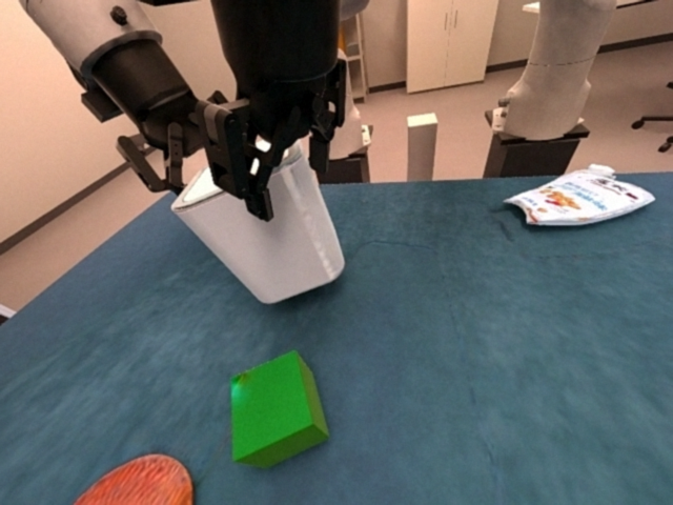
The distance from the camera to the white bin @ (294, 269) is 298 mm.
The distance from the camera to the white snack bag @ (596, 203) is 374 mm.
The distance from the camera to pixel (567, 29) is 450 mm.
